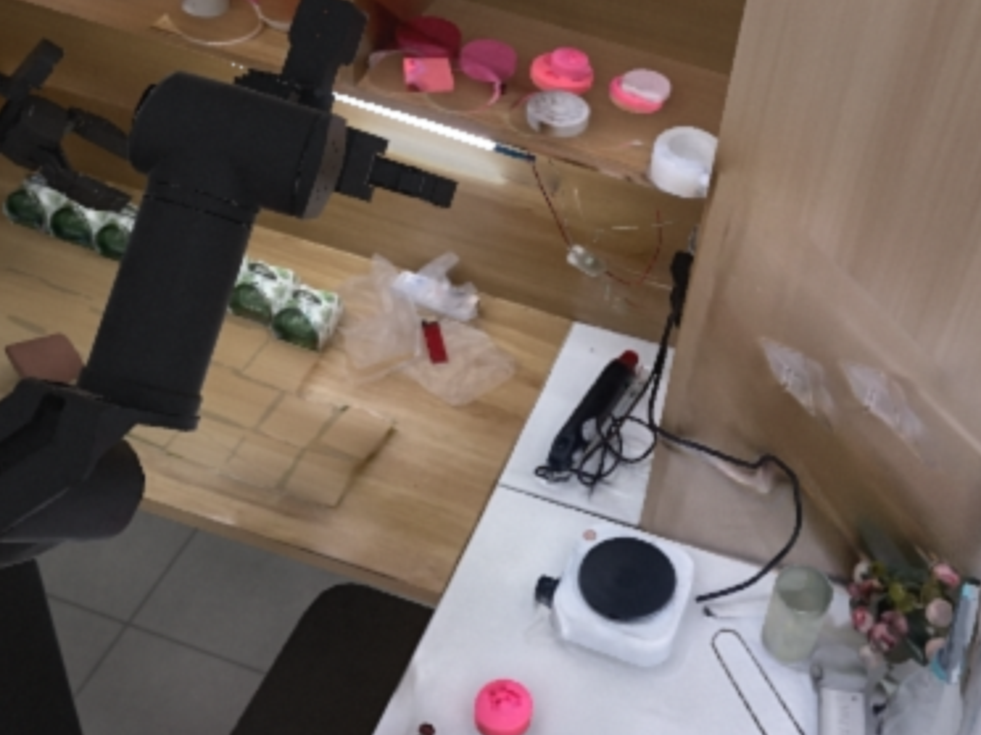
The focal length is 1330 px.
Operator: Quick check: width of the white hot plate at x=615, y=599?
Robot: Width-wise, the white hot plate at x=615, y=599 comes in at 0.16 m.
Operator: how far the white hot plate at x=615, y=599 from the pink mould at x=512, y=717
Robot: In the real scene, the white hot plate at x=615, y=599 and the pink mould at x=512, y=717 are separated by 0.16 m, point to point.
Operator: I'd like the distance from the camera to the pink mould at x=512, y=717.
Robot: The range from the camera to the pink mould at x=512, y=717 is 1.33 m.
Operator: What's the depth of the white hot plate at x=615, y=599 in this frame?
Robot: From the viewpoint of this photo, the white hot plate at x=615, y=599 is 1.41 m away.
